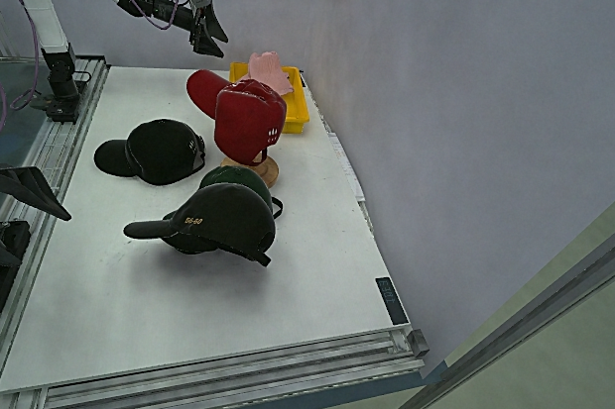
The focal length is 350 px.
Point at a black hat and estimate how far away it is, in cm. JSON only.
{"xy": [211, 210], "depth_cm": 55.5}
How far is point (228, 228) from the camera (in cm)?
54.2
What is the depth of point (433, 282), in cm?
62.8
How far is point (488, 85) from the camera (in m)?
0.476
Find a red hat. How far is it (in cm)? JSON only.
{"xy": [226, 102], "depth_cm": 71.9}
